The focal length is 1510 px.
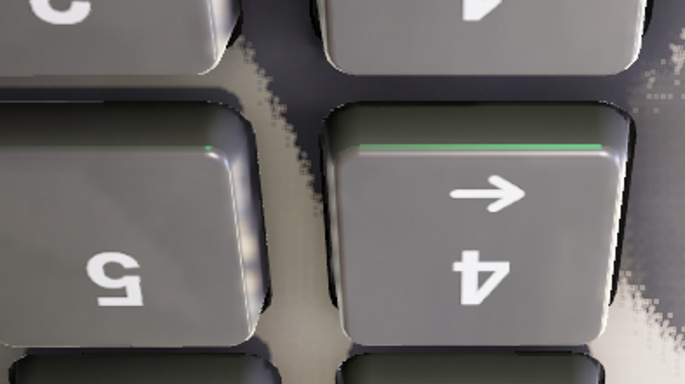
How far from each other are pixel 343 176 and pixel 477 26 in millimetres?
11

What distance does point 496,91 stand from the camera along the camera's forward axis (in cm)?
7.4

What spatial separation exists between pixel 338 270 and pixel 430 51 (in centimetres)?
1.5

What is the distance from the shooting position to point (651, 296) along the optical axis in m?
0.083

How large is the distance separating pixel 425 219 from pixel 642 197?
12 mm

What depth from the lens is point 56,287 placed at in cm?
8.0

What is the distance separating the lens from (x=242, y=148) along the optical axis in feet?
0.248

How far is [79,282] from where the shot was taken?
80 mm

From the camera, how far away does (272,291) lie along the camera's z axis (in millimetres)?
84

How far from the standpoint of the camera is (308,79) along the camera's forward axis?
0.074 m

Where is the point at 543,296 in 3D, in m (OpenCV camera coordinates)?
(0.011, 0.006, 0.079)

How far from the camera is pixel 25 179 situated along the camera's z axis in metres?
0.075

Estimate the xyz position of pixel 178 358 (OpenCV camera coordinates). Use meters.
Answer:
(-0.010, 0.010, 0.088)

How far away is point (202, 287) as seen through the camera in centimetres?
8.0

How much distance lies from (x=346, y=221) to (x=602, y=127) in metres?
0.014

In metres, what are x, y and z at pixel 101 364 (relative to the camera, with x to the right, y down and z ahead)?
(-0.014, 0.010, 0.088)
